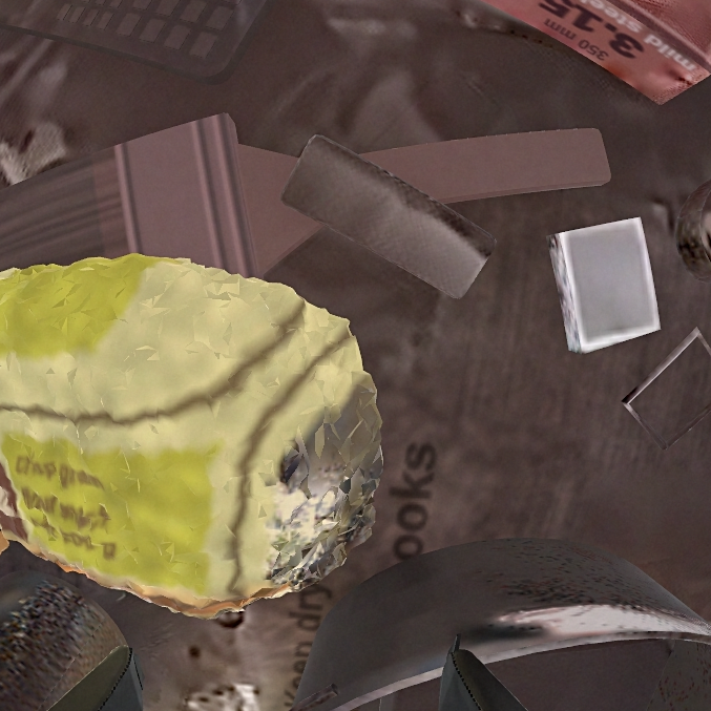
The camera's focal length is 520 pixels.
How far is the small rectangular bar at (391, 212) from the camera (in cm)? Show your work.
Real size ≈ 2.6 cm
Edges: (370, 250), (408, 182)
Size in pixels = √((408 − 370)² + (250 − 182)²) = 78 px
Depth = focal length × real size / size in pixels = 520 × 2.6 / 78 = 17.3 cm
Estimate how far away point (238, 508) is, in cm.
14.5
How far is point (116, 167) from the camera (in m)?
0.171
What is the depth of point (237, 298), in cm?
14.2
